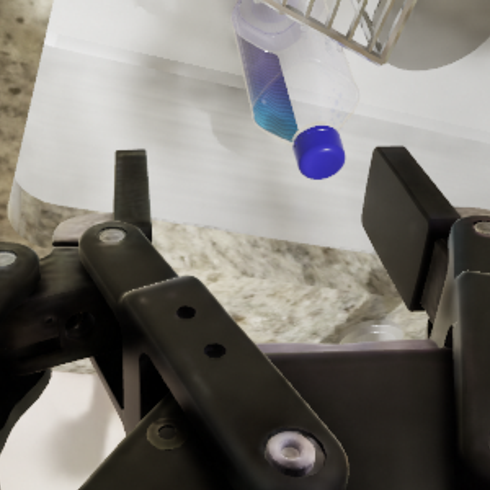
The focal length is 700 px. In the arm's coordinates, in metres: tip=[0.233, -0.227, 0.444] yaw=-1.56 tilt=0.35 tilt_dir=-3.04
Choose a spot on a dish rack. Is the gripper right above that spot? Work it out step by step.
Dish rack: at (374, 53)
Where the gripper would land: above the picture
Gap right in the picture ~ 0.108 m
Gap up in the picture ~ -0.107 m
Picture right, in the arm's axes = (cos(yaw), sin(yaw)) = (cos(-1.56), sin(-1.56)) = (0.011, -1.000)
Picture up, in the arm's axes = (-sin(yaw), cos(yaw)) = (1.000, 0.011)
Move = gap right * picture right + gap up * picture up = 0.108 * (0.011, -1.000) + (-0.107) * (1.000, 0.011) = (-0.106, -0.109) m
New position = tip + move = (0.233, -0.227) + (-0.106, -0.109) = (0.127, -0.336) m
Length of the move = sqrt((-0.106)**2 + (-0.109)**2) = 0.152 m
Lined up (within 0.02 m)? 0.152 >= 0.02, so no
